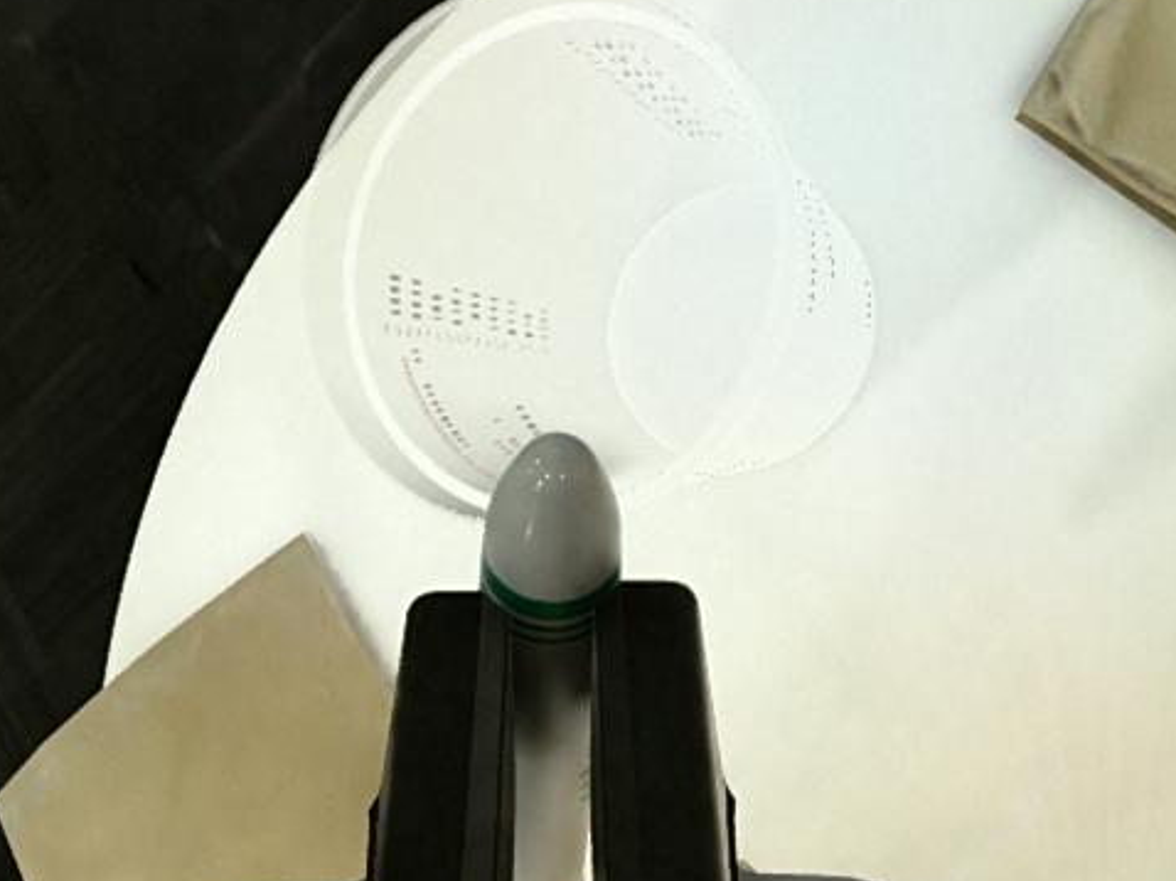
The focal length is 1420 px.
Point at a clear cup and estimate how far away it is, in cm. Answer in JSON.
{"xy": [643, 252], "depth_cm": 34.8}
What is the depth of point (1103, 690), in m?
0.307
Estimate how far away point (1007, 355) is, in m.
0.313
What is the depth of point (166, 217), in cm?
132.2
